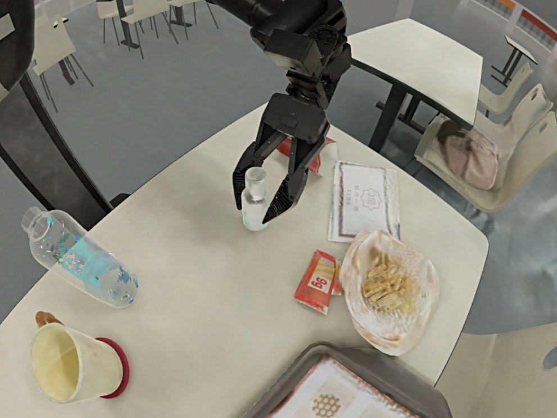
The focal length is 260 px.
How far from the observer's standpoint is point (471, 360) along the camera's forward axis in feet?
1.544

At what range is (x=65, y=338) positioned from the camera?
0.736ft

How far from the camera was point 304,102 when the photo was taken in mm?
313

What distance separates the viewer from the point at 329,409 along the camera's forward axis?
257 mm

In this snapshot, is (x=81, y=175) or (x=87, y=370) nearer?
(x=87, y=370)

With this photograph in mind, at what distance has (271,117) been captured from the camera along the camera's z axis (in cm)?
32.7

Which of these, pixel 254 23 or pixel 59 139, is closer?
pixel 254 23

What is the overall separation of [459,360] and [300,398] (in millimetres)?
559

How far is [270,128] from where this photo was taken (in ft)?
1.155

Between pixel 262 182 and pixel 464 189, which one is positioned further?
pixel 464 189

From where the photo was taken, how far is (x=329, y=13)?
11.13 inches

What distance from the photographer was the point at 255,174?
31.1 cm

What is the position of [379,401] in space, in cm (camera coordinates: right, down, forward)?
(13.4, 25.5, 26.0)

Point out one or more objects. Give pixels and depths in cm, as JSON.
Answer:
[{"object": "cream cup", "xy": [68, 358], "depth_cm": 22.9}, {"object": "red packet", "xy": [316, 292], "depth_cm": 34.1}, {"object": "small bottle", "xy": [252, 204], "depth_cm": 33.4}, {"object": "pink bag", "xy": [462, 145], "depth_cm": 86.3}, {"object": "clear water bottle", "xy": [96, 275], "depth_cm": 23.2}, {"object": "chair", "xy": [528, 156], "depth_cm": 71.5}]

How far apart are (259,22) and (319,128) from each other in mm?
191

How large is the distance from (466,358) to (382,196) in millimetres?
534

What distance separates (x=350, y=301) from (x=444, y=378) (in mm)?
536

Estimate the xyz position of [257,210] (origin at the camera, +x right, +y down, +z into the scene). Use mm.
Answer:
(-28, 3, 342)
